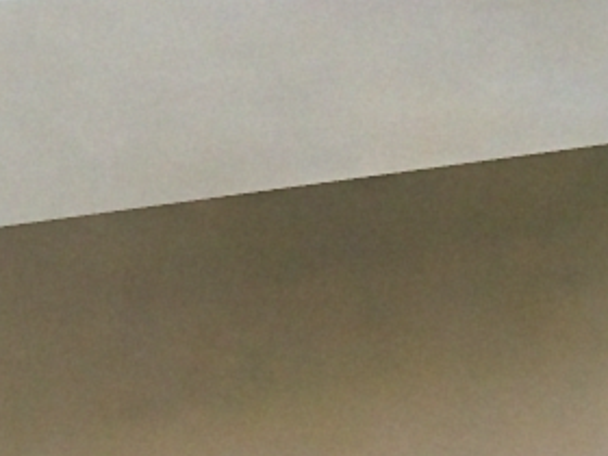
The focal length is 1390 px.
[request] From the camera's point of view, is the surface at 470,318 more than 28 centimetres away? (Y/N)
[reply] Y
